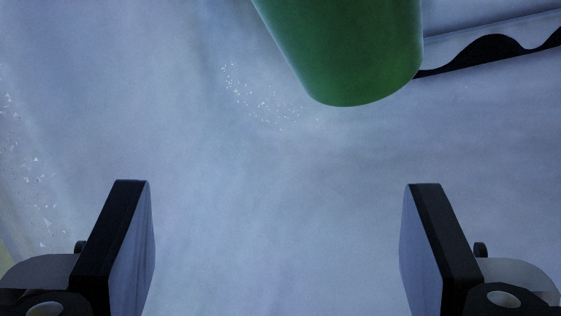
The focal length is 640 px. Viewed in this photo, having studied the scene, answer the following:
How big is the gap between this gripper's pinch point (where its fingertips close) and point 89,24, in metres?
0.101

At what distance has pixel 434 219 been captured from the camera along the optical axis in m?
0.118

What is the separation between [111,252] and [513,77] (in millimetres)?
270

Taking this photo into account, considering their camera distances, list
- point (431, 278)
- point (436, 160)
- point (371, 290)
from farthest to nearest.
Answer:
point (436, 160), point (371, 290), point (431, 278)

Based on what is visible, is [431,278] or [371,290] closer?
[431,278]

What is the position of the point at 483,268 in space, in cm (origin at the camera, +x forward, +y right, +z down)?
(10.8, 3.5, 1.9)

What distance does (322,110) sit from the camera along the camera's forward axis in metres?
0.340

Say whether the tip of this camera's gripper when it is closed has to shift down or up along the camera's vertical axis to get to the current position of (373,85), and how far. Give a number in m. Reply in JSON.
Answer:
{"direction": "up", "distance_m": 0.041}

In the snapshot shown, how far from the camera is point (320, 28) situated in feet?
0.791

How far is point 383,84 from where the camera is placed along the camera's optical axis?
0.870 feet

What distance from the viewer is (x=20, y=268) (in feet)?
0.347

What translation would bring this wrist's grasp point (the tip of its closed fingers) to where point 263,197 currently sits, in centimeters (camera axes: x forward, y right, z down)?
(16.8, -0.8, 0.8)

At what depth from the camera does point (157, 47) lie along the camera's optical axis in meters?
0.255

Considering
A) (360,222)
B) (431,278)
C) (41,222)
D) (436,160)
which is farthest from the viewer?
(436,160)

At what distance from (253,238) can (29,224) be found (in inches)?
4.89

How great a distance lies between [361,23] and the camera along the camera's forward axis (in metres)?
0.240

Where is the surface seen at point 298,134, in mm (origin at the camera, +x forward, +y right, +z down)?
(340, 10, -12)

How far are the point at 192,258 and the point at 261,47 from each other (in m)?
0.114

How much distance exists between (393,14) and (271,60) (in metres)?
0.094

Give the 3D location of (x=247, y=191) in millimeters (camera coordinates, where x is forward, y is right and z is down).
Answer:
(308, -16, 16)

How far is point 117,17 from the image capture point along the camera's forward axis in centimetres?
22.2

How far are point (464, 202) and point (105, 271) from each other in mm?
229

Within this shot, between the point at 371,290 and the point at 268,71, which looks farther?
the point at 268,71

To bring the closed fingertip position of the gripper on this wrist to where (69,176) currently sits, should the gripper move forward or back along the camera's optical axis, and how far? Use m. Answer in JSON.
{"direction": "forward", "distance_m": 0.050}

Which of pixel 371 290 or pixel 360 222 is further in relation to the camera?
pixel 360 222

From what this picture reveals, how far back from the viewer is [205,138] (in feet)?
0.990

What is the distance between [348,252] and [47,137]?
0.152 meters
